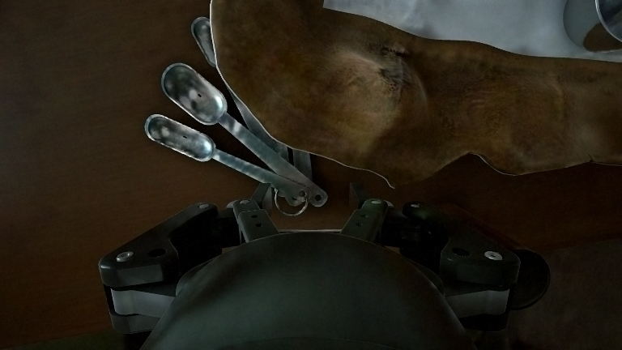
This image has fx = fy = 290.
If you stretched a string from the spot at column 14, row 105 straight to the spot at column 356, row 199, how long would it be?
[A] 7.8 centimetres
[B] 23.2 centimetres
[C] 13.5 centimetres
Answer: [B]
How far does the camera sit from the spot at column 356, row 199?
[A] 16.4 centimetres
[B] 10.4 centimetres
Answer: [A]
Report the depth value at the spot at column 280, row 158.
[A] 11.1 centimetres
[B] 19.5 centimetres
Answer: [B]
Which is nearer to the camera, would you say: the spot at column 137, row 295 or the spot at column 14, row 105?
[A] the spot at column 14, row 105
[B] the spot at column 137, row 295
Answer: [B]
